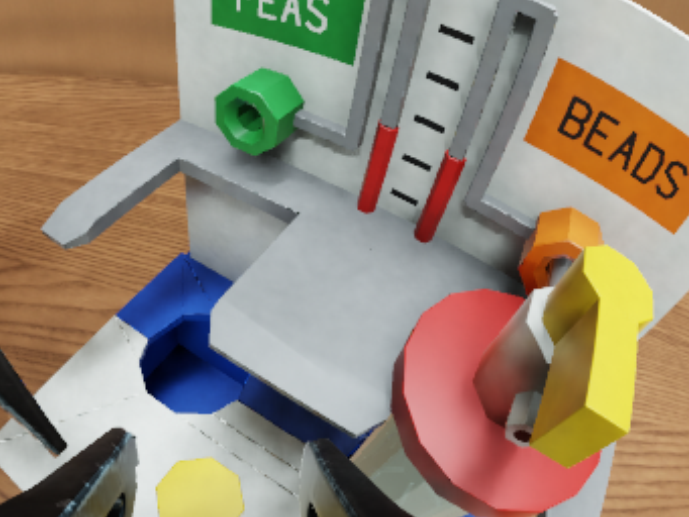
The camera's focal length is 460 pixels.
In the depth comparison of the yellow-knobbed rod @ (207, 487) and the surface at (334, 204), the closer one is the yellow-knobbed rod @ (207, 487).
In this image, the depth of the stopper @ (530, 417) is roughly 71 mm.
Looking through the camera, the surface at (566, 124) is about 92 mm away.
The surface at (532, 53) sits 82 mm from the camera.
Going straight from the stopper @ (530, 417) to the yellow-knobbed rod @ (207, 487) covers 62 mm.
